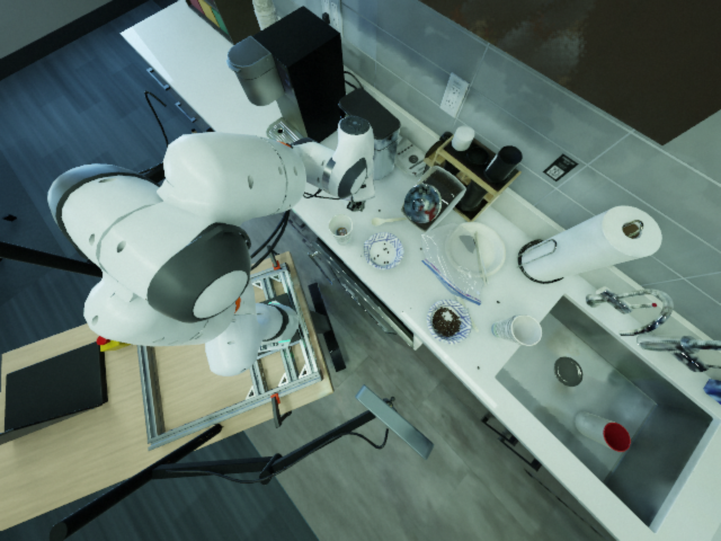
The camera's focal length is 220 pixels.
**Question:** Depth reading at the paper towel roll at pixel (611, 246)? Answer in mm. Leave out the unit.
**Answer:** 530

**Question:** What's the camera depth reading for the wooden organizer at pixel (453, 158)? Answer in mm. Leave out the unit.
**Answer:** 761

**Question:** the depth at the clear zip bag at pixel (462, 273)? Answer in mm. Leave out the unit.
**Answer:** 804

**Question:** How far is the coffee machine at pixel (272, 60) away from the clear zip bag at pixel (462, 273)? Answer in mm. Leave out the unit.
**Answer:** 963

